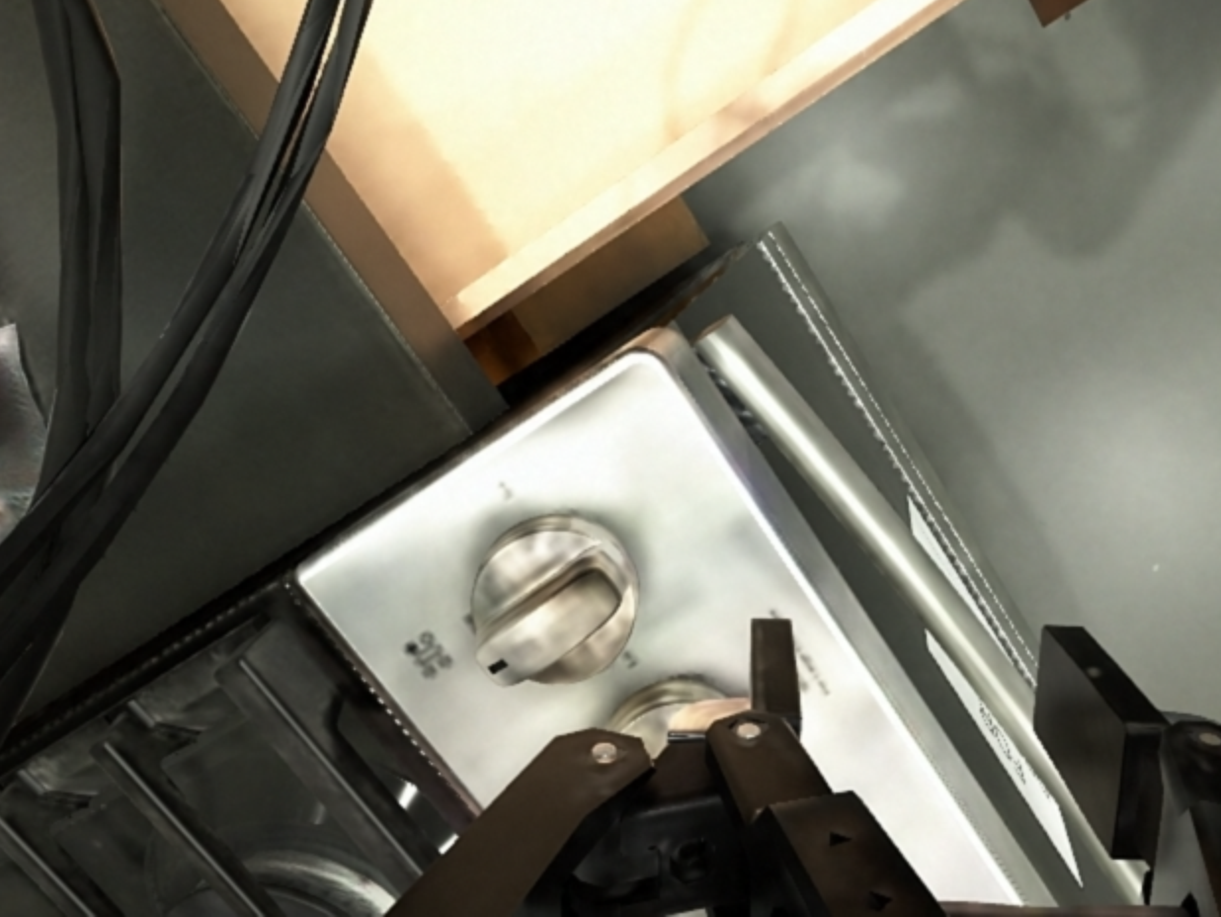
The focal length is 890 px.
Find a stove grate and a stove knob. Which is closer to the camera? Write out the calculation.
Stove grate: pixel (115, 742), depth ≈ 28.1 cm
Stove knob: pixel (560, 619), depth ≈ 24.8 cm
Depths: 24.8 < 28.1
Answer: stove knob
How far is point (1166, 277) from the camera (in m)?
1.108
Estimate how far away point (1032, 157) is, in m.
1.084
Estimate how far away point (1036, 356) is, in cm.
115.9
